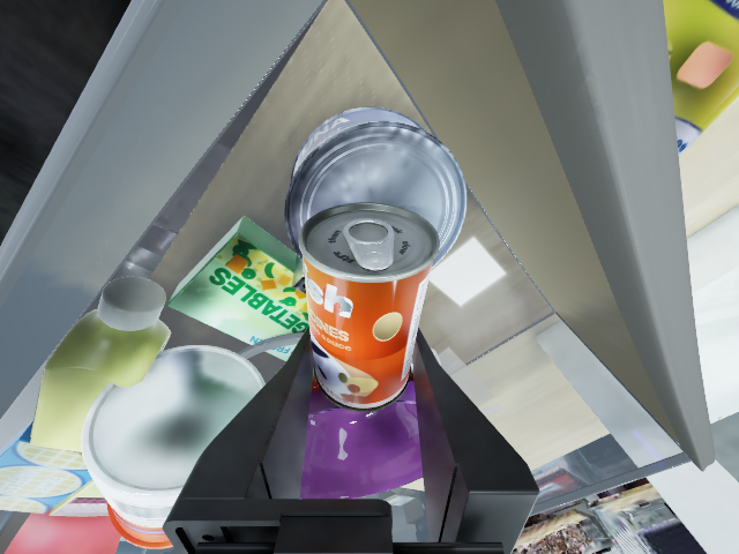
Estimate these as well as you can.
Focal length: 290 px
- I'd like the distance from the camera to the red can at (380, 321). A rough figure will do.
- 4 in
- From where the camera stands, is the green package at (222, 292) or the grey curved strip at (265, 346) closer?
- the green package
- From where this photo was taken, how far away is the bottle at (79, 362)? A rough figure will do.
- 6 in
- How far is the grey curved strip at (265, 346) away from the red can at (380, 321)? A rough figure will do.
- 4 in
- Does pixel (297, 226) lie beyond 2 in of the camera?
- yes
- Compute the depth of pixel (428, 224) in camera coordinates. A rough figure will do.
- 5 in
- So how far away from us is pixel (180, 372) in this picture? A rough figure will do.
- 7 in
